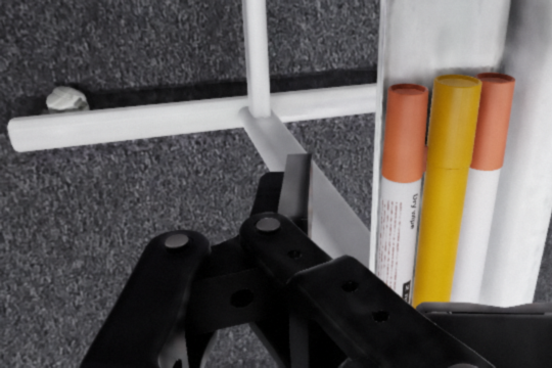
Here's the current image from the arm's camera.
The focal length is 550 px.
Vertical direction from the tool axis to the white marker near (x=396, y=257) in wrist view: down
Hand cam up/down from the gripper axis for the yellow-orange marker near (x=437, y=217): down
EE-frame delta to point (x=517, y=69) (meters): right: 0.055, up: 0.004, forward: 0.101
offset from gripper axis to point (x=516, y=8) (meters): right: 0.052, up: 0.030
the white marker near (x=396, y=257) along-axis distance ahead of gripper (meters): 0.066
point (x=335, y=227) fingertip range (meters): 0.406
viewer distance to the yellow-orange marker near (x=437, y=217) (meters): 0.259
